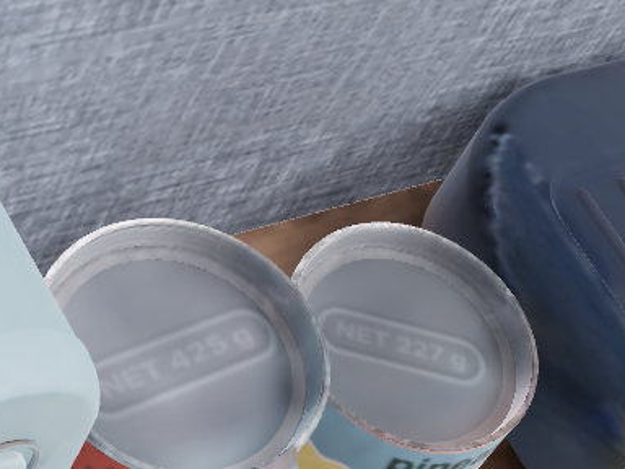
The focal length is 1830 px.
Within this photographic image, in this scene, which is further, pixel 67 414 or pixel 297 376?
pixel 297 376

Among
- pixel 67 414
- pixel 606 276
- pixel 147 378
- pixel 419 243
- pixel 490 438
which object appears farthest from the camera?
pixel 606 276

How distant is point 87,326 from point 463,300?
119 mm

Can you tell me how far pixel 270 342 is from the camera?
15.94 inches

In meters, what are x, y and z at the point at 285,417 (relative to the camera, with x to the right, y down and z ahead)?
(-0.006, 0.039, 0.395)

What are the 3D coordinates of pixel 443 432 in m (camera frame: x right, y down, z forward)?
(0.032, 0.048, 0.445)

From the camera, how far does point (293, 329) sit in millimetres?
408

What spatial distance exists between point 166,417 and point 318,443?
0.066 meters

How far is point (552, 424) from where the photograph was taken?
1.612 feet

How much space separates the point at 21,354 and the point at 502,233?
227 mm

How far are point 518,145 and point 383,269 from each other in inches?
2.74

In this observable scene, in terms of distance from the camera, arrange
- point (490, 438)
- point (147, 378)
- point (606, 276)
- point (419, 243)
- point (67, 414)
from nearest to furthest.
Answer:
point (67, 414), point (147, 378), point (490, 438), point (419, 243), point (606, 276)

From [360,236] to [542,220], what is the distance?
0.202 ft

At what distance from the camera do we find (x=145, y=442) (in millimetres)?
379

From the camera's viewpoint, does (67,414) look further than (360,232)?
No

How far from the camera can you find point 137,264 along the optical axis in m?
0.405

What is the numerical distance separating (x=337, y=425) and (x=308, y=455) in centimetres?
1.7

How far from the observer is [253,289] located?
1.351 ft

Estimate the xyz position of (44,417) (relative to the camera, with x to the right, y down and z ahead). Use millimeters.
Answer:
(-44, 30, 302)

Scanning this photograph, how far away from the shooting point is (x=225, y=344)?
0.400 meters

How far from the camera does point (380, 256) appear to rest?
0.470 meters

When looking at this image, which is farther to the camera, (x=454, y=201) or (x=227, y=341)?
(x=454, y=201)

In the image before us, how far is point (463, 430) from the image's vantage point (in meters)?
0.447
